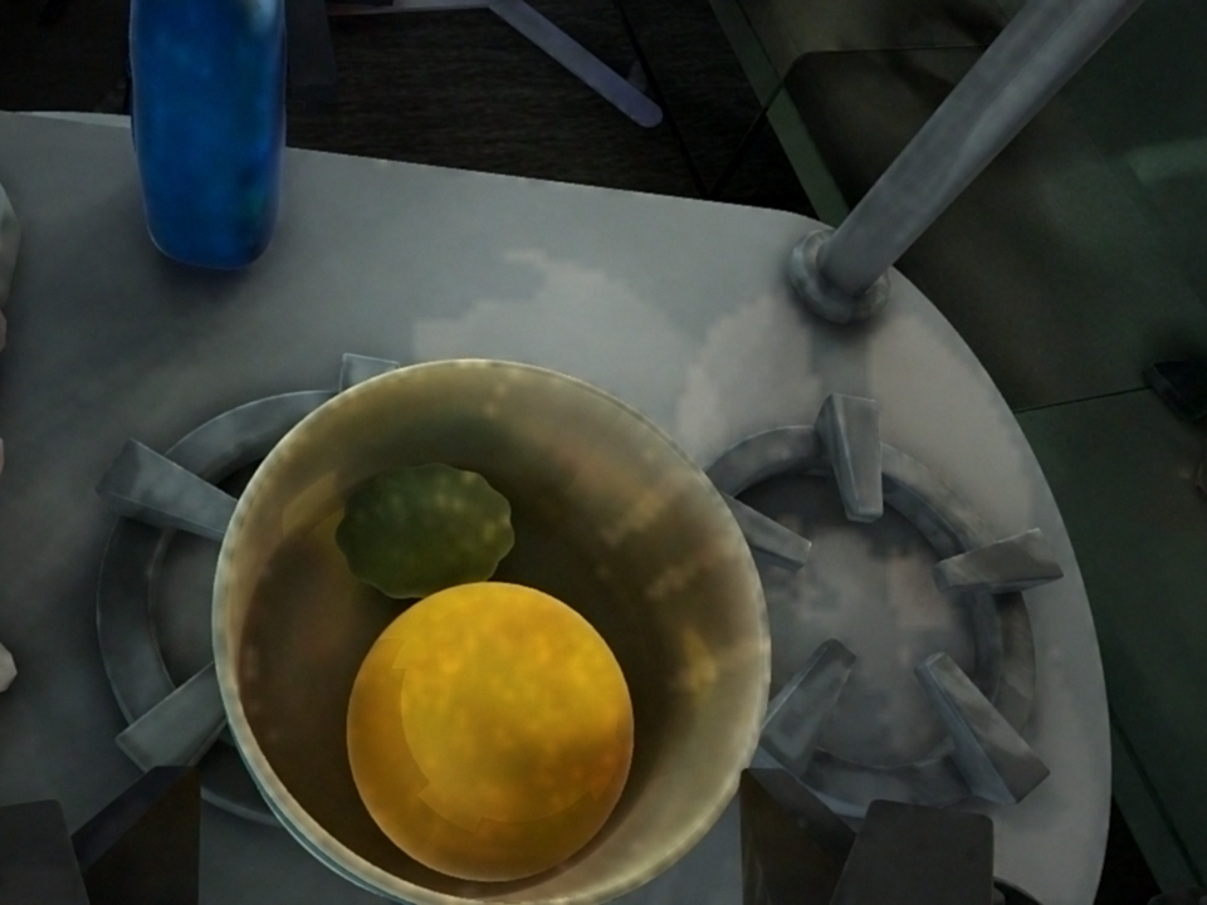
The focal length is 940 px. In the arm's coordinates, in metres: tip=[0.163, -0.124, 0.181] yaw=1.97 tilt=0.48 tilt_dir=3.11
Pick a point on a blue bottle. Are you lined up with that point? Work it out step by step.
Blue bottle: at (225, 103)
Spot straight below the gripper: (380, 867)
Offset right in the image ≈ -0.058 m
Offset up in the image ≈ 0.191 m
Image right, in the arm's axes = (cos(yaw), sin(yaw)) = (cos(1.97), sin(1.97)) = (-0.389, 0.921)
Image up, in the arm's axes = (-sin(yaw), cos(yaw)) = (-0.921, -0.389)
Move = offset right · image right + offset up · image up = -0.058 · (-0.389, 0.921) + 0.191 · (-0.921, -0.389) = (-0.153, -0.128) m
Goal = tip + move = (0.163, -0.124) + (-0.153, -0.128) = (0.010, -0.252) m
Length of the move = √((-0.153)² + (-0.128)²) = 0.199 m
Lined up (within 0.02 m)? 0.199 ≥ 0.02, so no
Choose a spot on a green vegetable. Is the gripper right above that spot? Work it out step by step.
Green vegetable: at (440, 509)
Spot straight below the gripper: (380, 867)
Offset right in the image ≈ 0.006 m
Offset up in the image ≈ 0.078 m
Image right, in the arm's axes = (cos(yaw), sin(yaw)) = (cos(1.97), sin(1.97)) = (-0.389, 0.921)
Image up, in the arm's axes = (-sin(yaw), cos(yaw)) = (-0.921, -0.389)
Move = offset right · image right + offset up · image up = 0.006 · (-0.389, 0.921) + 0.078 · (-0.921, -0.389) = (-0.074, -0.025) m
Goal = tip + move = (0.163, -0.124) + (-0.074, -0.025) = (0.089, -0.149) m
Length of the move = √((-0.074)² + (-0.025)²) = 0.078 m
Lined up (within 0.02 m)? 0.078 ≥ 0.02, so no
